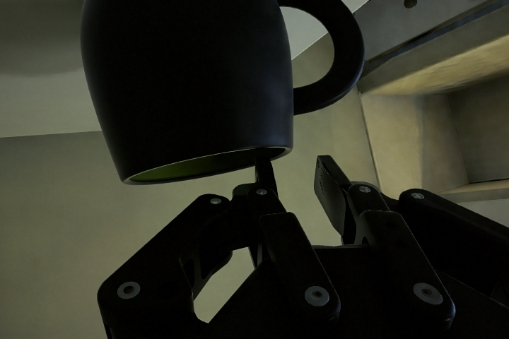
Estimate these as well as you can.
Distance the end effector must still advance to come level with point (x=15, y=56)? Still 8.4cm.
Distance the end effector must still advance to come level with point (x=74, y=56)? Still 9.9cm.
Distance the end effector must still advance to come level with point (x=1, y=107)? Still 15.0cm.
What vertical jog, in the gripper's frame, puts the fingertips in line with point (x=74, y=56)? It's 5.1cm up.
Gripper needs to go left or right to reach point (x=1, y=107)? Left.
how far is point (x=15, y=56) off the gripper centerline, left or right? That's 18.2cm to the left.
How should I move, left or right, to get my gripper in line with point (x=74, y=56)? Confirmed: left.
